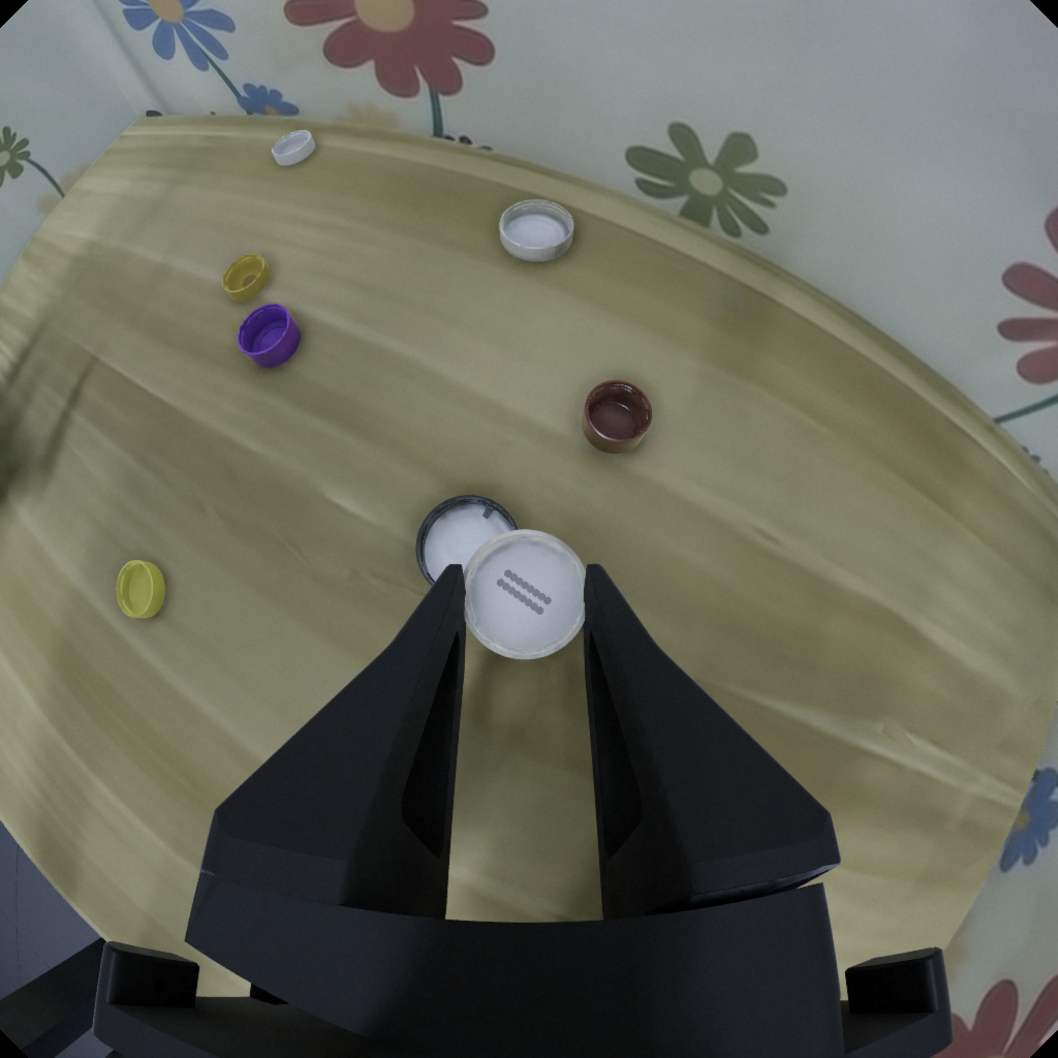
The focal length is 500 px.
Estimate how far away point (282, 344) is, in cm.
22.0
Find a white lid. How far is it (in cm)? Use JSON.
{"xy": [536, 234], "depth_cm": 24.3}
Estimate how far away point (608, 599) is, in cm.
9.4
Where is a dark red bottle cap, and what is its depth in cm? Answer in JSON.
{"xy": [609, 409], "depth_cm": 22.5}
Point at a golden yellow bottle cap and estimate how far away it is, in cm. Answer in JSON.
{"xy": [252, 280], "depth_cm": 24.2}
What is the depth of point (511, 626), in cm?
12.3
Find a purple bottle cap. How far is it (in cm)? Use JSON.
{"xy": [270, 338], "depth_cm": 23.4}
